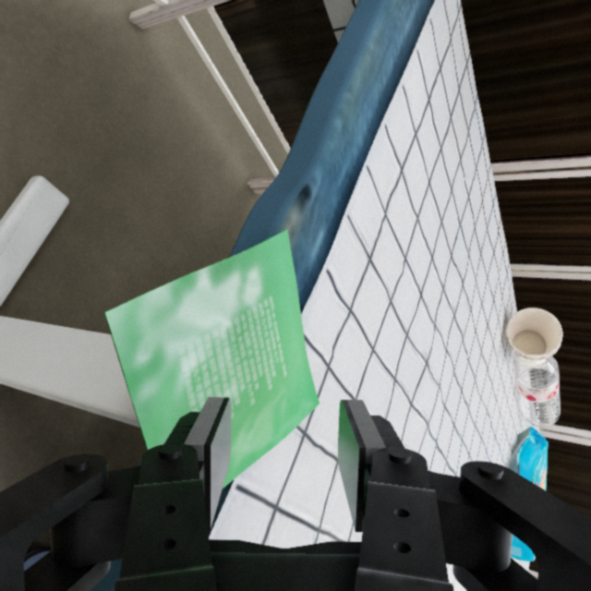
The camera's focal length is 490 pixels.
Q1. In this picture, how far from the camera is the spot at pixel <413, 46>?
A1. about 351 millimetres

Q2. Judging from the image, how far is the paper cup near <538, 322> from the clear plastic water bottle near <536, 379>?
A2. about 122 millimetres

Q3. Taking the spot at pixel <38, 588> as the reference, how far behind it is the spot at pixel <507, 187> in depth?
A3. about 976 millimetres

